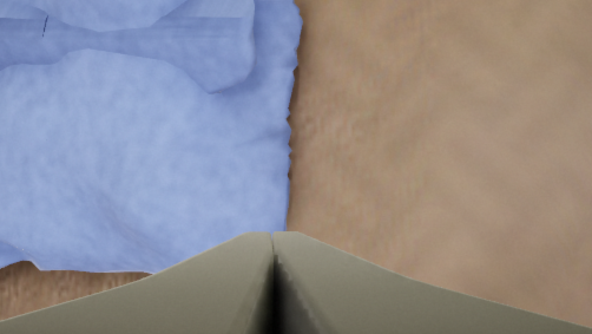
Q1. Which one is deeper in the image, the point at (x=70, y=281) or the point at (x=409, y=247)?
A1. point at (x=70, y=281)

Q2. Tell me the distance between the camera and the point at (x=21, y=302). In millimetres, please. Just the number.
A2. 209

Q3. Estimate how far the point at (x=21, y=302) lies from the point at (x=160, y=61) in the physical scene. In millimetres, please. Just the number.
A3. 86

Q4. So how far away from us is the point at (x=160, y=61) in this picture? In millimetres, please. Just the number.
A4. 164

Q5. What's the distance to the point at (x=142, y=220) from the camera position? In millimetres, please. Just the number.
A5. 164

Q6. depth from camera for the point at (x=260, y=48)
In millimetres, please. Just the number.
A6. 172

Q7. What's the distance from my viewpoint to the point at (x=24, y=228)? In millimetres, please. Just the number.
A7. 184

